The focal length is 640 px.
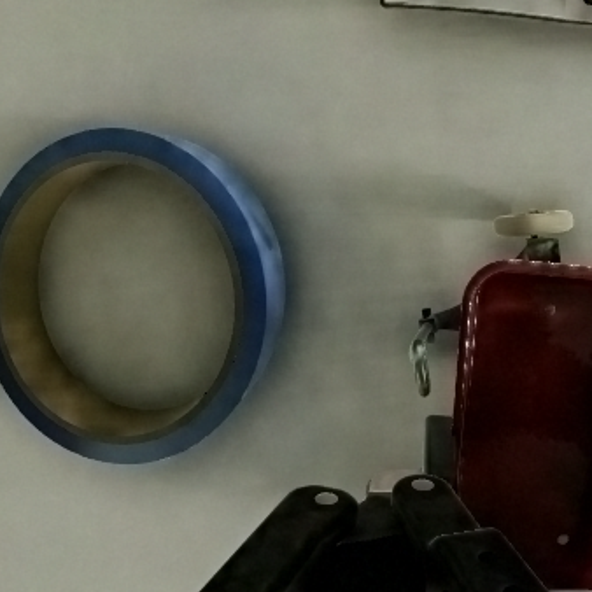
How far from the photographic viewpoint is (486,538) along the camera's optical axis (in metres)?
0.090

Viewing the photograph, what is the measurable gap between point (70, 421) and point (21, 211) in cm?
6.4

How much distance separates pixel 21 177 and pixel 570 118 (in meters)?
0.159

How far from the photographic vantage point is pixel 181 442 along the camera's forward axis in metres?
0.180

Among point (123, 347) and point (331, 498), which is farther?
point (123, 347)

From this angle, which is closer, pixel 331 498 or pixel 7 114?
pixel 331 498

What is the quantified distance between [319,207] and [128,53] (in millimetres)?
80

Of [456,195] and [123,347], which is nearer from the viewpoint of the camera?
[456,195]

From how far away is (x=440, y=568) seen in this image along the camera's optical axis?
3.51 inches

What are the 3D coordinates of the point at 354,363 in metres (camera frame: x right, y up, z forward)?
(0.018, -0.020, 0.192)

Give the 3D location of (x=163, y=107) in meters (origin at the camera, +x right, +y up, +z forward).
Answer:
(-0.042, 0.058, 0.192)

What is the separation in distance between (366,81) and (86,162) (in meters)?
0.082

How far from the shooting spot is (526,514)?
162mm

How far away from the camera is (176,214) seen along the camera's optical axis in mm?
196

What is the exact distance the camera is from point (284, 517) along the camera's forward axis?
0.353 feet

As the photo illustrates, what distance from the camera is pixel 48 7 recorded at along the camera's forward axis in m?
0.195

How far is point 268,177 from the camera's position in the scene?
189mm
